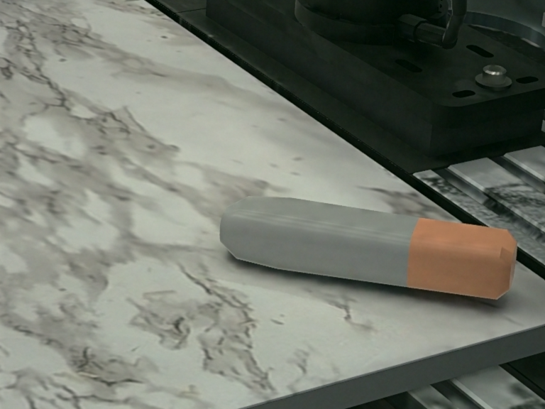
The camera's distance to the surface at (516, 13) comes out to 0.924 m.
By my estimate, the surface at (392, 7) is 0.805 m from the camera.
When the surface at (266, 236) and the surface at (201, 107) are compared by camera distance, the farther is the surface at (201, 107).
